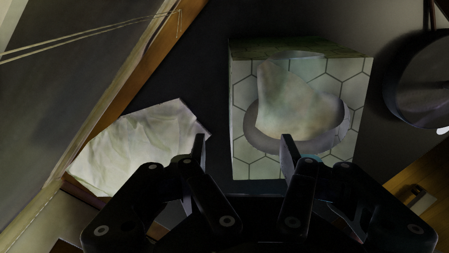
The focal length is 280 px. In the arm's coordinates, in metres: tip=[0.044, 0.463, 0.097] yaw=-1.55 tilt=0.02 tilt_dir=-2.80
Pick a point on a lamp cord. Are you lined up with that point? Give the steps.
Lamp cord: pixel (431, 8)
Spot straight below the gripper: (240, 126)
Offset right in the picture ≈ 0.220 m
Offset up in the picture ≈ 0.088 m
Picture right, in the arm's axes = (cos(yaw), sin(yaw)) = (cos(-1.55), sin(-1.55)) = (0.021, -1.000)
Picture up, in the arm's axes = (-sin(yaw), cos(yaw)) = (1.000, 0.021)
Move = offset right * picture right + offset up * picture up = 0.220 * (0.021, -1.000) + 0.088 * (1.000, 0.021) = (0.093, -0.218) m
Target = tip + move = (0.044, 0.463) + (0.093, -0.218) = (0.137, 0.245) m
Length of the move = sqrt(0.093^2 + (-0.218)^2) = 0.237 m
Lined up (within 0.02 m)? 0.237 >= 0.02, so no
